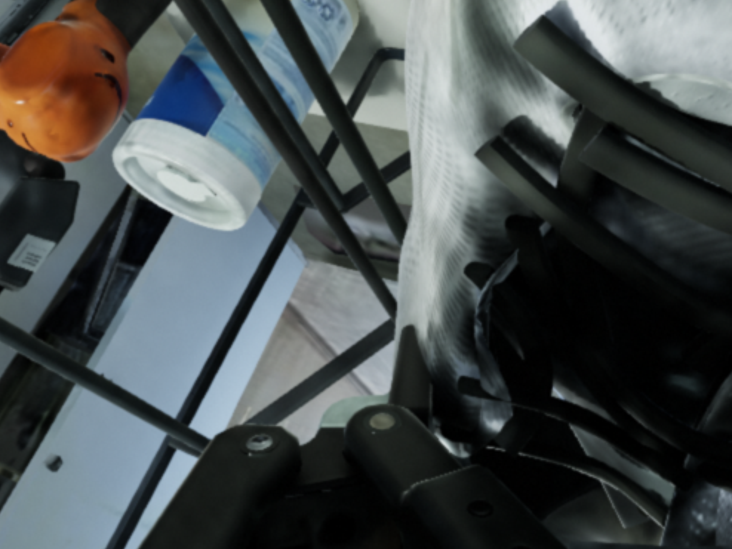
How big is the depth gap between the spot at <360, 432> and the spot at <626, 3>?
[A] 2cm
[B] 1cm
[C] 4cm
[C] 4cm
how far the spot at <572, 210> from the spot at <381, 54>
[A] 28cm
[B] 41cm
[C] 59cm
[D] 20cm
[C] 59cm
How far away from the viewer does the spot at <572, 210> sit?
[A] 34cm
[B] 18cm
[C] 5cm
[D] 10cm
[D] 10cm
camera to the spot at <611, 428> distance pls
[A] 7cm
[B] 12cm
[C] 22cm
[D] 40cm
[B] 12cm
Tell me whether the spot at <445, 277> is closer to the camera than the spot at <381, 54>.
[A] No
[B] Yes
[B] Yes
Depth reading at the spot at <654, 52>?
[A] 4cm
[B] 8cm
[B] 8cm
